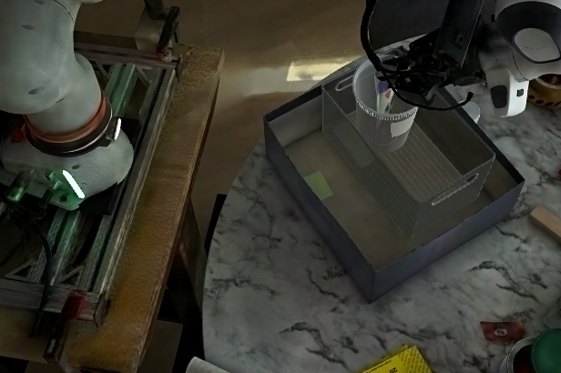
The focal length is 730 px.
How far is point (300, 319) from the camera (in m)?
1.076
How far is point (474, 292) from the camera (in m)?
1.094
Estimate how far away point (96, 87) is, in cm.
104.4
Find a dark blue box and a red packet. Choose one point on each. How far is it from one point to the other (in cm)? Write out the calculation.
Dark blue box: pixel (378, 272), depth ≈ 99.5 cm
Red packet: pixel (509, 332), depth ≈ 105.1 cm
Difference across the image ≈ 21.7 cm
Depth difference = 105.1 - 99.5 = 5.6 cm
Total distance = sqrt(difference across the image^2 + depth difference^2) = sqrt(21.7^2 + 5.6^2) = 22.4 cm
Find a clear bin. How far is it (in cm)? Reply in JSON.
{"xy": [432, 164], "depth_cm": 121.2}
